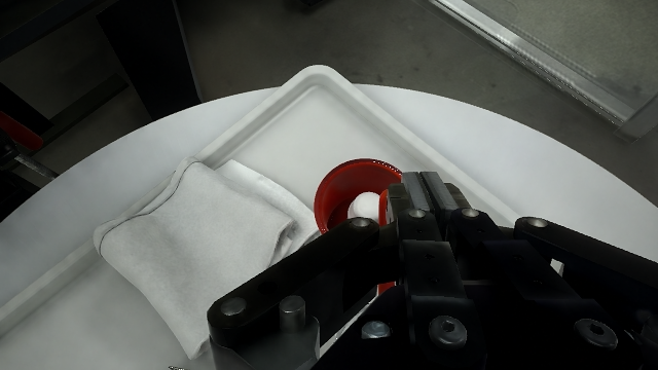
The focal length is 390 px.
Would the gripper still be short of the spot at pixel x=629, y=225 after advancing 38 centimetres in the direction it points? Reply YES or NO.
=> NO
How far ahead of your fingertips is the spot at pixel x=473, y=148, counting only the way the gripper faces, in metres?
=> 0.288 metres
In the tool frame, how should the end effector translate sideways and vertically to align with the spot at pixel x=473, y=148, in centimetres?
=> 12.3 centimetres right and 7.5 centimetres down
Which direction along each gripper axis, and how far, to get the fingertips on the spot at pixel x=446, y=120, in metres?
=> 0.096 metres right, 0.050 metres down and 0.317 metres forward
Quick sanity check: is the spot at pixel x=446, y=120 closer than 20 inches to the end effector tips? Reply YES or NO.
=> YES
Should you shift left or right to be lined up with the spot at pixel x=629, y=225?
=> Right
